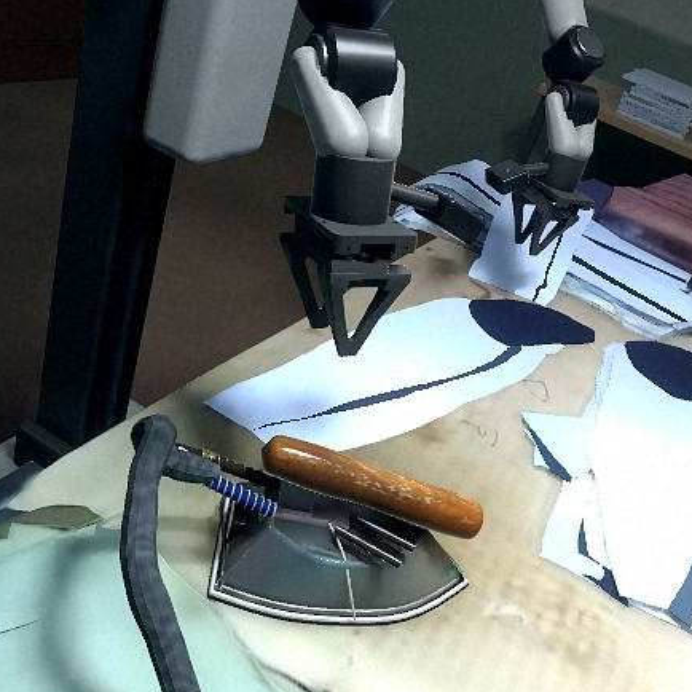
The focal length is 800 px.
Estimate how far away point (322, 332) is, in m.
0.94
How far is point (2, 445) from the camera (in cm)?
142.1
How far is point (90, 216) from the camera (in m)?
1.15
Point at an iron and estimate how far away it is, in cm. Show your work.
Position in the image: (372, 523)
Edges: (296, 621), (336, 451)
Size in pixels = sqrt((336 - 296)**2 + (621 - 451)**2) = 175 px
Physical size ~ 12.6 cm
Depth = focal length * physical size / size in pixels = 800 * 12.6 / 175 = 57.6 cm
